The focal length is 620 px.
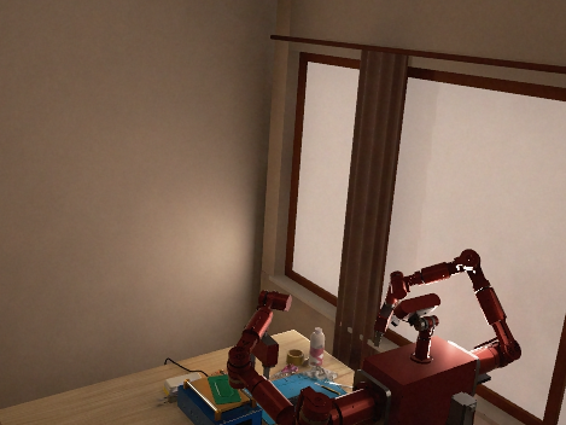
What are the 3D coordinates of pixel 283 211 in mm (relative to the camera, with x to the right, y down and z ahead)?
(3, -2, 3197)

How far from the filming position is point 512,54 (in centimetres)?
192.2

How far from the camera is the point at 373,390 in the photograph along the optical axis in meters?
1.676

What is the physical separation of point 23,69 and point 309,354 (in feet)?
5.103

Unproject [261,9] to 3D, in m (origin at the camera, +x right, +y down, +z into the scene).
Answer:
(-0.097, -0.948, 2.966)

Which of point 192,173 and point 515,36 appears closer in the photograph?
point 515,36

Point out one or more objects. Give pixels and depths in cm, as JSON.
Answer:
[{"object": "blue separator machine", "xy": [210, 415], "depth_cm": 201.2}]

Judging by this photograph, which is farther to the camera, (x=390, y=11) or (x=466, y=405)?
(x=390, y=11)

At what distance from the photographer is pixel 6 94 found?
2.496m

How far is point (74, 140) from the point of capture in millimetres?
2674

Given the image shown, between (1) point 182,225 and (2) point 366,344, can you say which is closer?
(2) point 366,344

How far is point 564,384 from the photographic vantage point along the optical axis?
6.385 ft

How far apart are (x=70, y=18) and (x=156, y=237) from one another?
1002mm

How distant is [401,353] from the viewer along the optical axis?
1.816 metres

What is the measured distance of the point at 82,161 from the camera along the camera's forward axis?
2714 mm

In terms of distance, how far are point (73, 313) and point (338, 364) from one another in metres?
1.210

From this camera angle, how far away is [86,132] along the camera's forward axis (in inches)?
105.92

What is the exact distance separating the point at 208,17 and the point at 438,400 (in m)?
1.937
